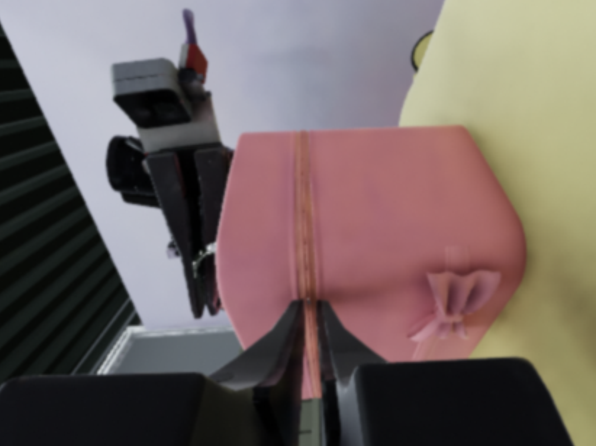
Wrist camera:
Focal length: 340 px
What's the range from the camera to the spot at (242, 32)?
around 748 millimetres
Camera-to-spot at (402, 303) range?
around 156 millimetres
Give me the range from the camera to the spot at (482, 28).
around 179 millimetres
Is the spot at (122, 129) or is the spot at (444, 148) the farther one from the camera?
the spot at (122, 129)
